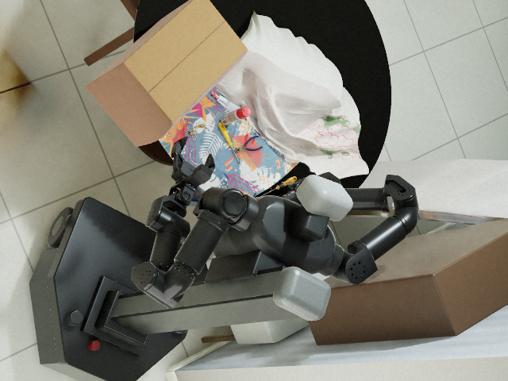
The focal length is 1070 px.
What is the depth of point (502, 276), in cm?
328.5
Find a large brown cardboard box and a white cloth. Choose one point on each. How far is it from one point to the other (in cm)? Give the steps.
Large brown cardboard box: at (182, 49), depth ≈ 333.3 cm
White cloth: at (293, 95), depth ≈ 368.7 cm
Gap across the image ≈ 37.8 cm
Depth gap = 368.7 - 333.3 = 35.4 cm
Total distance = √(gap across the image² + depth gap²) = √(37.8² + 35.4²) = 51.8 cm
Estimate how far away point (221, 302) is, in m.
3.153
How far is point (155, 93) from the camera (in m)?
3.253
